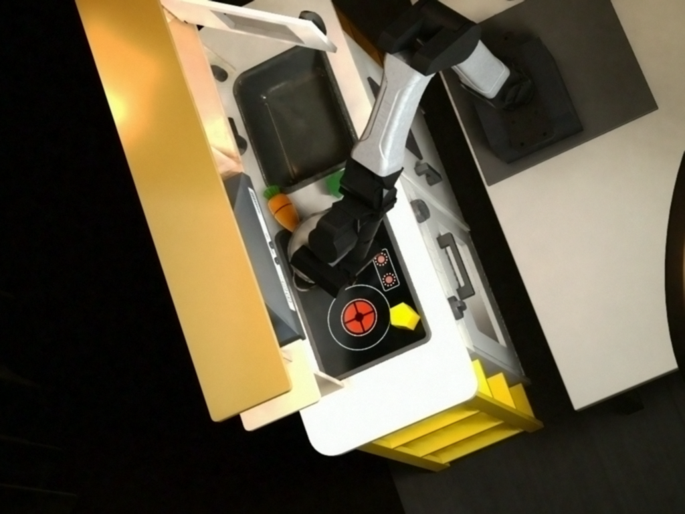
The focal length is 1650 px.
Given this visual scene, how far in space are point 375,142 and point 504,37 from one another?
1.480 ft

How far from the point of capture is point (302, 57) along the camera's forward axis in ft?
9.345

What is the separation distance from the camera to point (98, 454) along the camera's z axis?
11.230 ft

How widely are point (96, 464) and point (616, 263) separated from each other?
1269 mm

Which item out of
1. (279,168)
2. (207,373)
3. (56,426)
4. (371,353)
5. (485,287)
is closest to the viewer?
(207,373)

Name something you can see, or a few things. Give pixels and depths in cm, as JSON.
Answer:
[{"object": "door", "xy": [269, 23], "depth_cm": 245.4}, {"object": "yellow block", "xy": [403, 312], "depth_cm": 263.1}, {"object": "carrot", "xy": [287, 215], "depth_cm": 274.3}]

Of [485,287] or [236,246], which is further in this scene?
[485,287]

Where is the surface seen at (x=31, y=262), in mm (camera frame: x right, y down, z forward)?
(-673, 12, 3568)

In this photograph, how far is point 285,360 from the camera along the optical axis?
7.931 ft

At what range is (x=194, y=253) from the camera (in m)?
2.375

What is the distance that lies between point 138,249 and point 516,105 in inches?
43.63

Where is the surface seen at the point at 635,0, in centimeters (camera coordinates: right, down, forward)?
(49.4, -43.3, 278.2)

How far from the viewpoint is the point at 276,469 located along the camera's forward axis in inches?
129.30

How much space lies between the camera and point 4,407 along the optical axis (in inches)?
132.43

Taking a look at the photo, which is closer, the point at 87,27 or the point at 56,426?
the point at 87,27

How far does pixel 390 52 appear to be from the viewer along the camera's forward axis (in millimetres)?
2304

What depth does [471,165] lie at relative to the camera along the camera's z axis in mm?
3281

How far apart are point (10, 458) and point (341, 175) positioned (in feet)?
3.318
